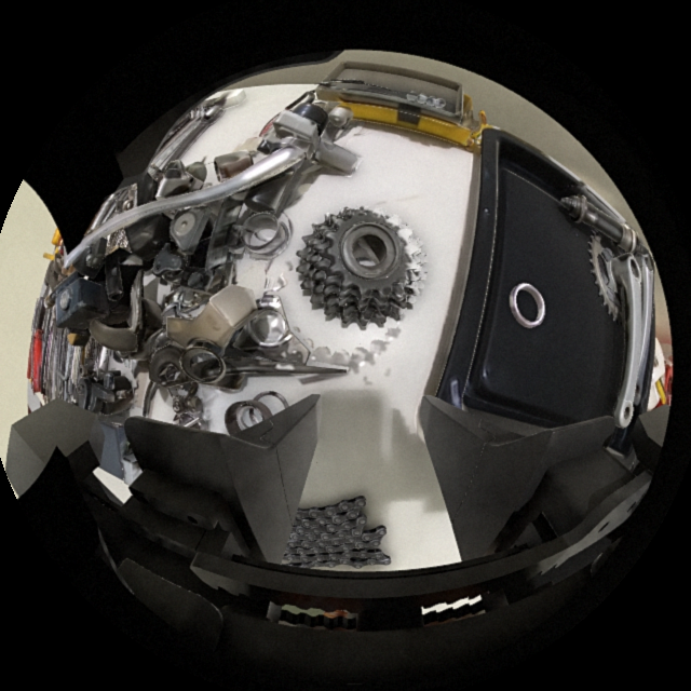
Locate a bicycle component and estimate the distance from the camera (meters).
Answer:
[103,271], 0.127 meters

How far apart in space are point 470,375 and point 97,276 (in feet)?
1.007

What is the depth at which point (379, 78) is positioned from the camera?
0.539ft

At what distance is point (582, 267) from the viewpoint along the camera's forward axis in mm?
170

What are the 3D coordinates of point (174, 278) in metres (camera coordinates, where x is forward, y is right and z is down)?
(0.169, -0.142, -0.056)

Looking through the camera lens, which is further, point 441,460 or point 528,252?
point 528,252

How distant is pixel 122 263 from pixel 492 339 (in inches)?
11.62

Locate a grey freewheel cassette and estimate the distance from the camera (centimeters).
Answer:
(370, 285), 15.0 centimeters

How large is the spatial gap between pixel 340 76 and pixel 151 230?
0.875 feet

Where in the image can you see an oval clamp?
(165, 357)

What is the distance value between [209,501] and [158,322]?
0.192 m

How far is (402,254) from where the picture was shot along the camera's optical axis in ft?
0.494

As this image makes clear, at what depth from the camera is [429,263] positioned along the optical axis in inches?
7.07

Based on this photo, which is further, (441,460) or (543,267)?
(543,267)

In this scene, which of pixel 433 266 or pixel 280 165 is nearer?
pixel 280 165

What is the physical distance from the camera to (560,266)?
0.559ft

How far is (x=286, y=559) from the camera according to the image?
0.158 metres

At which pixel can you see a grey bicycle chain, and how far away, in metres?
(343, 520), 0.160 metres

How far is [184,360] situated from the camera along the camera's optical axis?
12.7 cm

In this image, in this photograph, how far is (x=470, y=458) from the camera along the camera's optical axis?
2.44 inches

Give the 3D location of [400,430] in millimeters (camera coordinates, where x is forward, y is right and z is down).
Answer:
(171, 40, 61)
